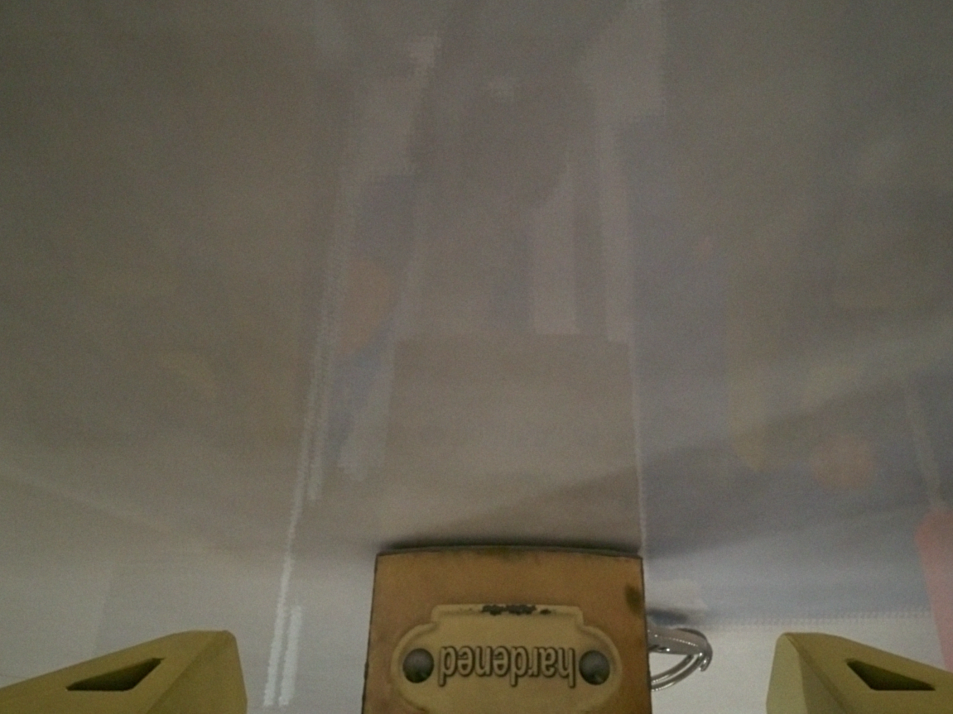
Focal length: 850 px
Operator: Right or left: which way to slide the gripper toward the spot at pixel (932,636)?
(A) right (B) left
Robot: (A)
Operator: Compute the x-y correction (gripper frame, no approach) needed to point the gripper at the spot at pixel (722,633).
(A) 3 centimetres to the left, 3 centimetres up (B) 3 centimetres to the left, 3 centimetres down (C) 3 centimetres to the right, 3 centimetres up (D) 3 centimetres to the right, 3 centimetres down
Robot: (D)
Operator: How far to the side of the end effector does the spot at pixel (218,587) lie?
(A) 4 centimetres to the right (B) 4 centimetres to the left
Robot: (B)
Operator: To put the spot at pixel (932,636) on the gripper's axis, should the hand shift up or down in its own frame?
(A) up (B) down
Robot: (B)
